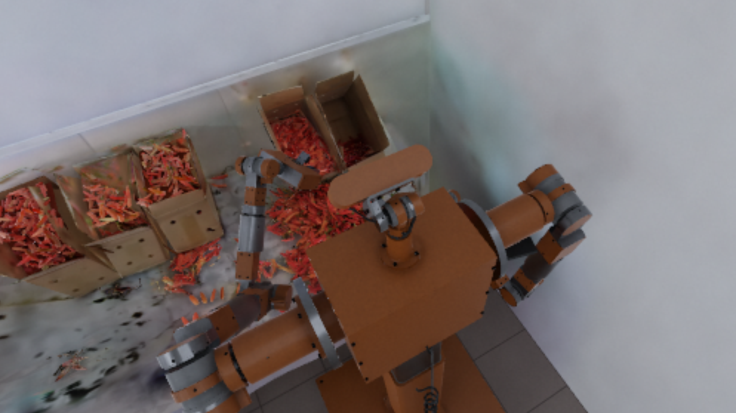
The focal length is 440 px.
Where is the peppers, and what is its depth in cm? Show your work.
Position in the image: (105, 212)
Endpoints: (87, 204), (130, 192)
Apparent size = √((130 - 87)² + (204 - 192)²) = 45 px
Physical size ≈ 13.0 cm
Depth = focal length · physical size / apparent size = 440 · 13.0 / 45 = 127.1 cm
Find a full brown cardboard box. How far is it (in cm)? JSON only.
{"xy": [175, 218], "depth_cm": 134.0}
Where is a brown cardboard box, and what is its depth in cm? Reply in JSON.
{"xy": [333, 102], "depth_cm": 167.6}
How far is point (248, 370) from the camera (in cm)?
68.6
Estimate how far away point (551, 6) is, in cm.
109.7
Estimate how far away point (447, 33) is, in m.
1.59
